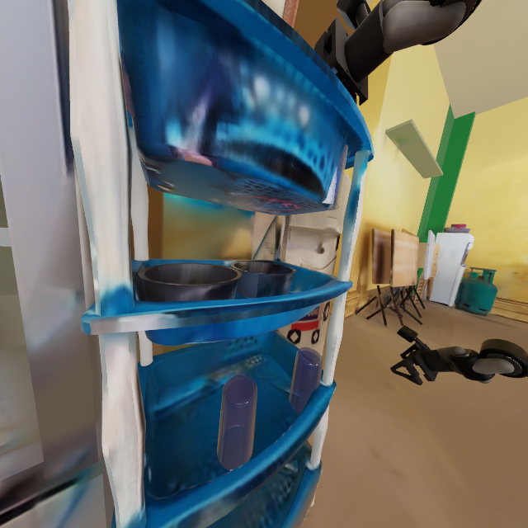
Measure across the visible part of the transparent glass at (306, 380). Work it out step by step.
Real span ≈ 6.5 cm
Opposite edges: (292, 378), (320, 383)
Span in the image = √((320 − 292)² + (383 − 378)²) = 28 px
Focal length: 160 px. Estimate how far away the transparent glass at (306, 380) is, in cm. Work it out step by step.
Distance = focal length × real span / span in the image = 160 × 6.5 / 28 = 37.1 cm
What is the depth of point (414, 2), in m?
0.19
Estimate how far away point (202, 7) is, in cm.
13.2
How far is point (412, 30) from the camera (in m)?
0.20
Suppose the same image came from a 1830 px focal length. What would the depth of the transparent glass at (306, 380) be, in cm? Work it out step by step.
Distance = focal length × real span / span in the image = 1830 × 6.5 / 28 = 424.8 cm
